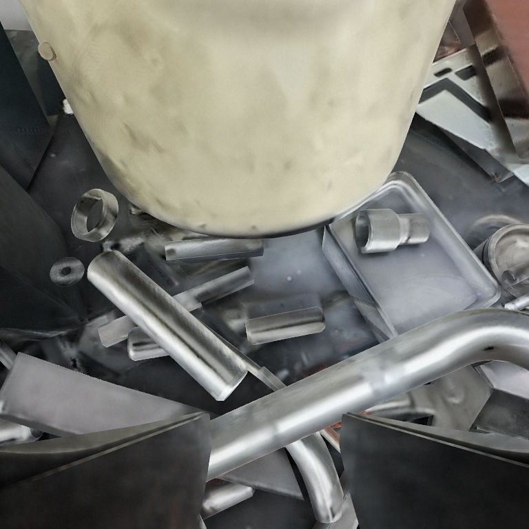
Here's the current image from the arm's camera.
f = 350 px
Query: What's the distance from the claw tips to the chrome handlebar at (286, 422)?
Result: 5.5 cm.
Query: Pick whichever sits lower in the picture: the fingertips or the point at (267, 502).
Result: The point at (267, 502).
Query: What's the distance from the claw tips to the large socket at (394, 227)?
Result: 15.8 cm.
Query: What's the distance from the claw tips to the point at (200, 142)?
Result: 11.4 cm.
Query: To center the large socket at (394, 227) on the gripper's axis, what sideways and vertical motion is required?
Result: Right: 7.7 cm, then up: 1.5 cm.
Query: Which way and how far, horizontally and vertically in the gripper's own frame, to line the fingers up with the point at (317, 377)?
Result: Right: 2.0 cm, then down: 2.8 cm.
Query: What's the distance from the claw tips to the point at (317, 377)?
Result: 6.3 cm.
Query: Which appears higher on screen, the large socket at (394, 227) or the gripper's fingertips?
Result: The large socket at (394, 227).
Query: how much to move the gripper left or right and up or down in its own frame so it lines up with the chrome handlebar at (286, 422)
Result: Right: 0.6 cm, then down: 3.9 cm.
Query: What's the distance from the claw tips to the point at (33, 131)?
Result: 29.0 cm.
